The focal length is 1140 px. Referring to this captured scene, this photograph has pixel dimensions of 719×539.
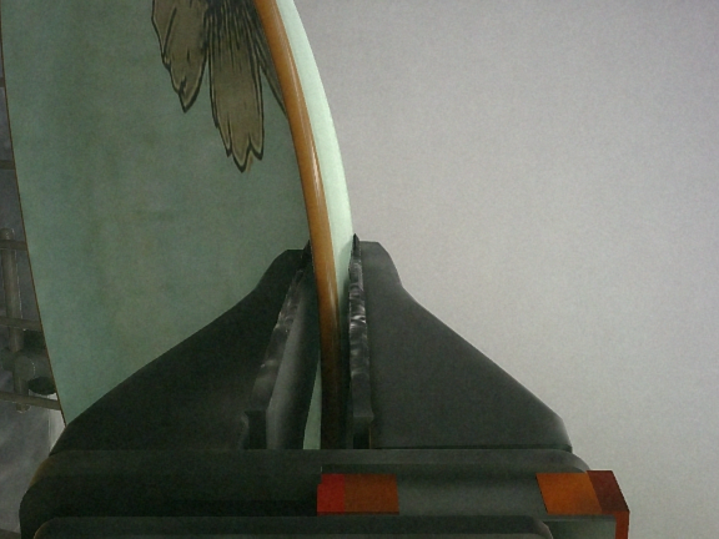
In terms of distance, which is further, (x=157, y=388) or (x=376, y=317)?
(x=376, y=317)

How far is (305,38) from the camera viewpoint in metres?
0.187

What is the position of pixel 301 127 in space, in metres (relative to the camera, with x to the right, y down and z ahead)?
(-0.009, -0.021, 0.167)

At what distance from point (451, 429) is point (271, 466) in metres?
0.021

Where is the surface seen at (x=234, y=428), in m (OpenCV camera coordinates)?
(-0.014, 0.018, 0.127)

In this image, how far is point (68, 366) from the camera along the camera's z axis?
0.332 m

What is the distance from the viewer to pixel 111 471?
11.7 cm

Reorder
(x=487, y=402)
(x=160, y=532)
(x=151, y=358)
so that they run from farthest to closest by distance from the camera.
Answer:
(x=151, y=358) → (x=487, y=402) → (x=160, y=532)

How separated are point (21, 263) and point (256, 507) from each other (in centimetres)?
36.8

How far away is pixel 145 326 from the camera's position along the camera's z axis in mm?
300

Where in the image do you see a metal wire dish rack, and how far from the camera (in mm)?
(35, 376), 416 mm

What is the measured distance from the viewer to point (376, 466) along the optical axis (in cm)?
11.8

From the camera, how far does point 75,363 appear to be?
331 mm

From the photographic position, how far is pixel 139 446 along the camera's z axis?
123 mm

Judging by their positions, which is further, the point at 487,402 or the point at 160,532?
the point at 487,402

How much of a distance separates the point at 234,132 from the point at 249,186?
0.45 inches

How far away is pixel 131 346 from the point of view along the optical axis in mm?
312
